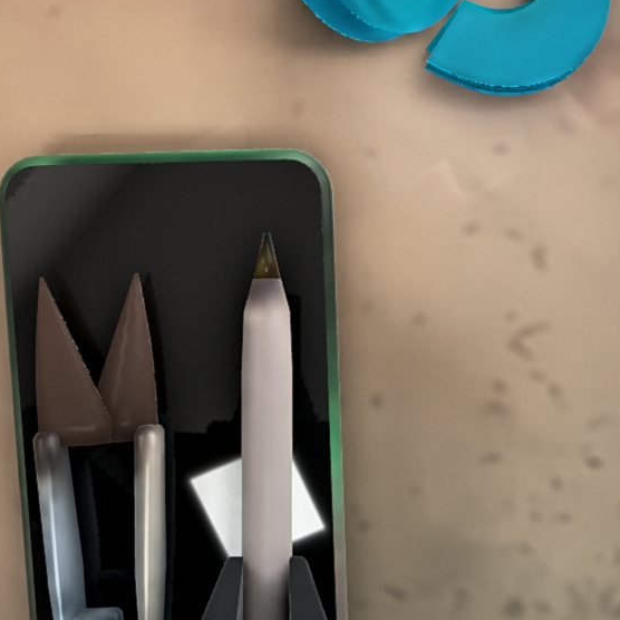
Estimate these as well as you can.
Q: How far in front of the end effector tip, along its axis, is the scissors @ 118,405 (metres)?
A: About 0.023 m.
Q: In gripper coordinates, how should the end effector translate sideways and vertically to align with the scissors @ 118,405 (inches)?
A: Move 1.3 in to the left and 1.1 in up.
